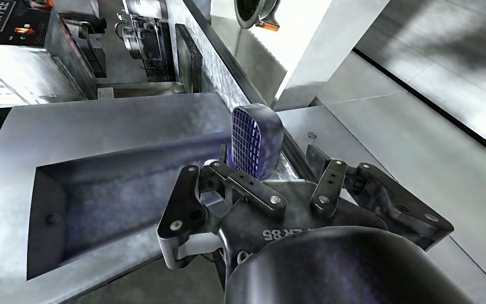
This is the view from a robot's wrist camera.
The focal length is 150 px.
The lateral offset of the point at 268,88 from the gripper fingertips is seven centimetres to the right.
For the fingertips to be even with the point at 268,88, the arm must advance thirty-eight centimetres.
The fingertips would draw even with the point at 313,104 after a forward move of twenty-four centimetres.
The point at 281,77 sits thirty-five centimetres from the gripper's fingertips.
For alignment with the point at 313,104, the direction of travel is right.
